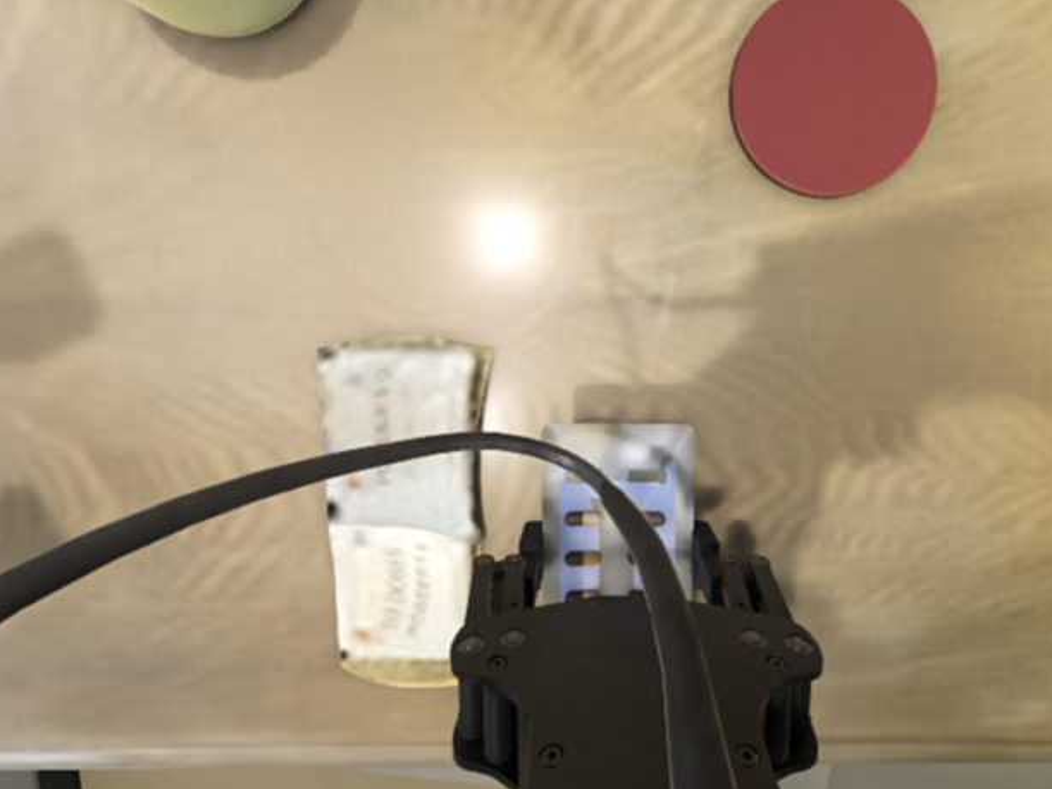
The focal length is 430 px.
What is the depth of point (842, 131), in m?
0.187
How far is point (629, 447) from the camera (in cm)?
16.7
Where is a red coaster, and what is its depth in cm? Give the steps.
Pixel: (846, 43)
Opposite edges: (755, 166), (910, 11)
Span in the image = √((910 - 755)² + (166 - 11)²) = 219 px
Real span ≈ 9.0 cm
Depth = focal length · real span / span in the image = 430 · 9.0 / 219 = 17.7 cm
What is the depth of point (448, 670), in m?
0.210
